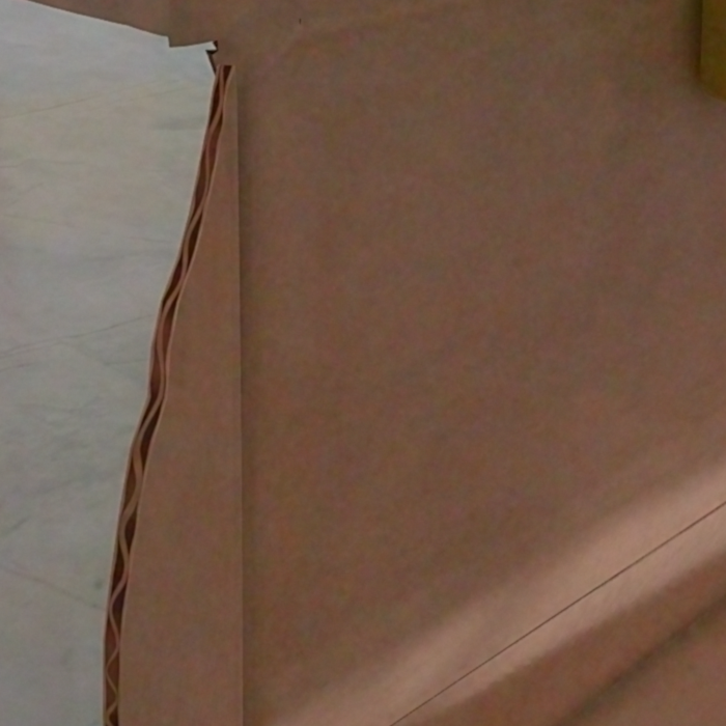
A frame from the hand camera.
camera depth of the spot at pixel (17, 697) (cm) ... 21.2
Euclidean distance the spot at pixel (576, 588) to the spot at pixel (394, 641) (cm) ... 4.1
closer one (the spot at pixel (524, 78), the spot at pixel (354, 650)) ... spot at pixel (524, 78)
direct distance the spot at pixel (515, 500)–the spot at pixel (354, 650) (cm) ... 2.9
